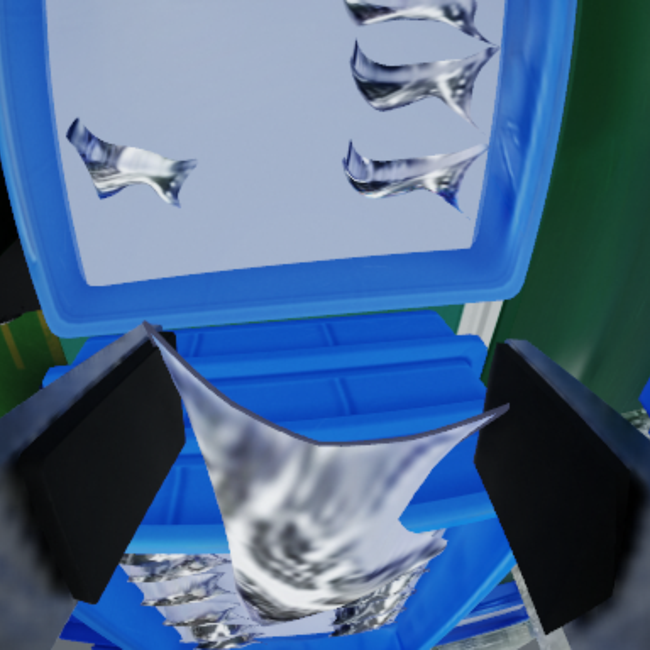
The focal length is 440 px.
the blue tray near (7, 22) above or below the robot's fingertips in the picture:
Above.
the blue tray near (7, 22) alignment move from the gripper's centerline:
200 mm to the left / 160 mm up.
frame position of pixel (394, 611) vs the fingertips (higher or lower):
Lower.
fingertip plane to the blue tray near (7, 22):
147 mm.
